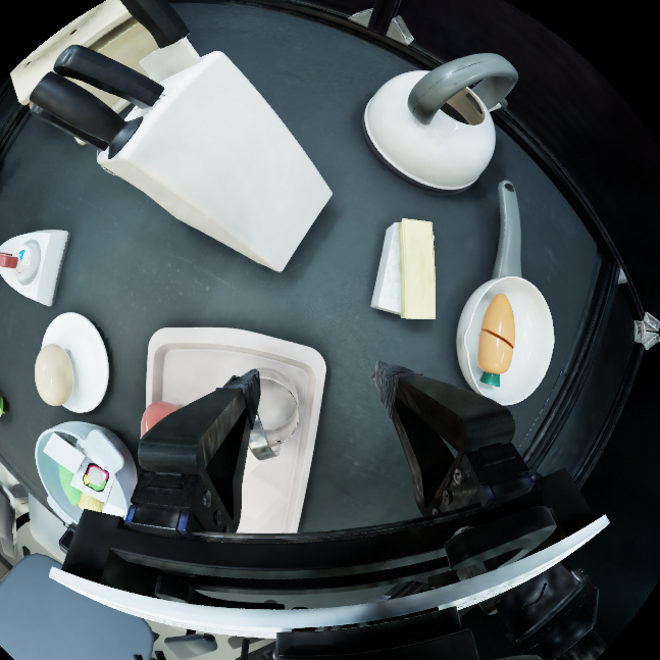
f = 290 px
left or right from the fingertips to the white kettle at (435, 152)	right
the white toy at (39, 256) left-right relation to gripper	left
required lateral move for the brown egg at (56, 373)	left
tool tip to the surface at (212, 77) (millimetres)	156
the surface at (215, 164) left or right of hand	left
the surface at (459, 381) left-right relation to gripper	right
